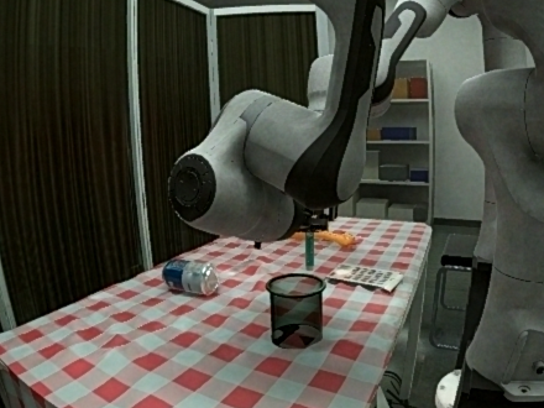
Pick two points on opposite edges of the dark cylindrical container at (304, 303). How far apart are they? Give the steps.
True size ≈ 7.6 cm
Edges: (270, 310), (322, 310)
Size in pixels = 322 - 270 = 52 px
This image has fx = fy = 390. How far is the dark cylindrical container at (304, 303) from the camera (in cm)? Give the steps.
Depth = focal length * true size / size in pixels = 390 * 7.6 / 52 = 57.0 cm
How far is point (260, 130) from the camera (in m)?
0.400
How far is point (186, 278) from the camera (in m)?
0.768
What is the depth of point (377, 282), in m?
0.762
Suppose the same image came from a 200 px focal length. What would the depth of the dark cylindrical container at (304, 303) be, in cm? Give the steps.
Depth = focal length * true size / size in pixels = 200 * 7.6 / 52 = 29.2 cm
